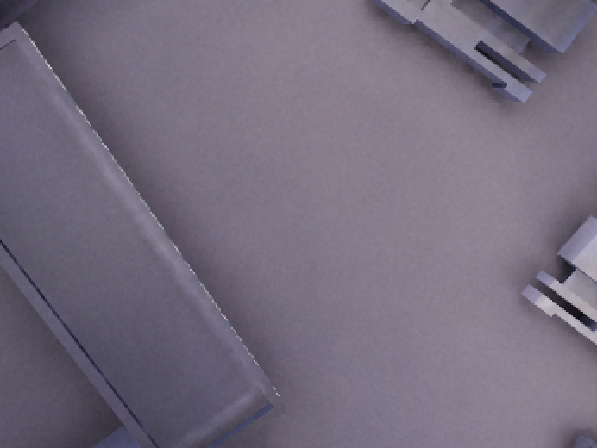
measured depth of the surface at [544, 348] (cm)	9.6
3D dist the surface at [544, 348] to the surface at [111, 173] (cm)	5.9
distance the surface at [378, 288] to the surface at [571, 259] (cm)	2.2
the surface at [111, 173] z distance from camera (cm)	7.2
